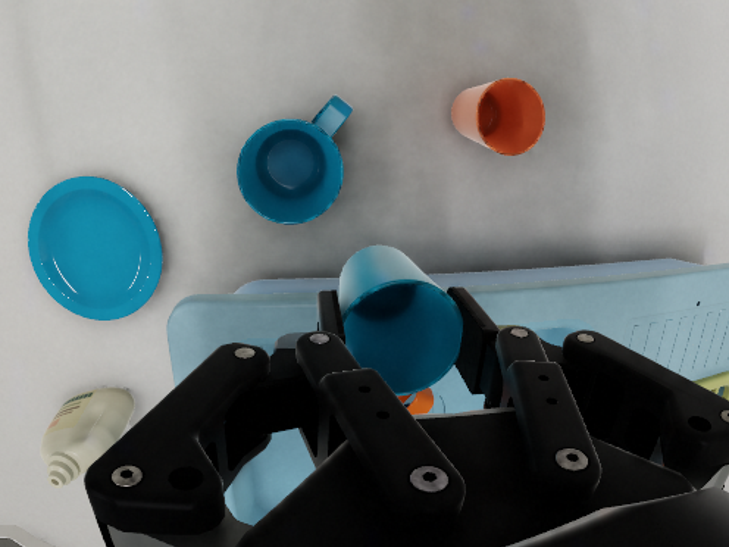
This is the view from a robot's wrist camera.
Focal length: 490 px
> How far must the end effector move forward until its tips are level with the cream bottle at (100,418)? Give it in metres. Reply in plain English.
In the gripper's forward direction, the gap from the tips to the cream bottle at (100,418) measures 0.097 metres.
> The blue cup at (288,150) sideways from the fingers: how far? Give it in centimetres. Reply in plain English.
The sideways correction needed to align the end effector with the blue cup at (288,150) is 3.8 centimetres to the left.
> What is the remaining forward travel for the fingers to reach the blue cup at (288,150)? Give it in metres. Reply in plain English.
Looking down the gripper's axis, the fingertips are behind the blue cup at (288,150) by 0.137 metres.
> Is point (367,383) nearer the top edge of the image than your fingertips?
No.
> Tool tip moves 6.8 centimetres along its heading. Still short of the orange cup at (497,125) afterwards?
yes
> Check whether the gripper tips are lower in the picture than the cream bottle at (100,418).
No.
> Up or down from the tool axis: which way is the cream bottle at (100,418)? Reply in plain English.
To aim directly at the cream bottle at (100,418), the end effector must shift, in its own frame, down.
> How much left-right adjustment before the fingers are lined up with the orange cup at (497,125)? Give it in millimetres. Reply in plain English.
Measured left/right from the fingertips, the orange cup at (497,125) sits 92 millimetres to the right.
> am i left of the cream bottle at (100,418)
no
